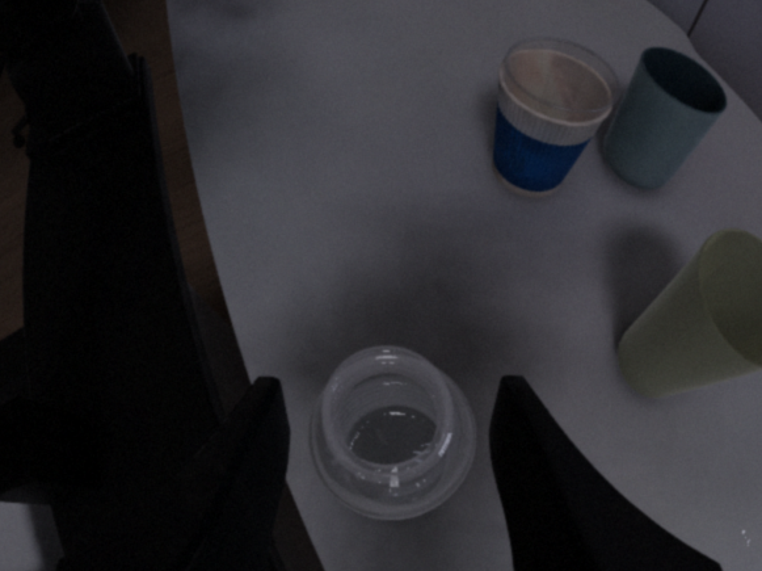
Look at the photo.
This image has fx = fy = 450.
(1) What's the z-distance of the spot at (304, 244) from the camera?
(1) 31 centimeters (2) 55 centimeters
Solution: (1) 31 centimeters
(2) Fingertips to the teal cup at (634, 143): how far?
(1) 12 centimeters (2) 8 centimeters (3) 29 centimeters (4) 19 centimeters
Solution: (3) 29 centimeters
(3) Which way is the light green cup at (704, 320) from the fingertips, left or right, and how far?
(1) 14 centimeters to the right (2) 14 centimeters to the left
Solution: (1) 14 centimeters to the right
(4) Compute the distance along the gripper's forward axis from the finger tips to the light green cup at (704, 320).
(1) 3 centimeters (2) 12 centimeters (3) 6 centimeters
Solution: (3) 6 centimeters
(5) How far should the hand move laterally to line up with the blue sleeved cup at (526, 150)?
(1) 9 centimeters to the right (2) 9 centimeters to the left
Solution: (1) 9 centimeters to the right
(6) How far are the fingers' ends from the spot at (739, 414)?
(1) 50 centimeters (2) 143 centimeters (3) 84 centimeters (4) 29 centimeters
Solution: (4) 29 centimeters
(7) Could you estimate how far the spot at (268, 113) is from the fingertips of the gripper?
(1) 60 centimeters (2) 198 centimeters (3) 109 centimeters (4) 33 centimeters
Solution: (4) 33 centimeters
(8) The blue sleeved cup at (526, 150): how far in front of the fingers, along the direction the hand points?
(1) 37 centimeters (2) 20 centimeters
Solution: (2) 20 centimeters
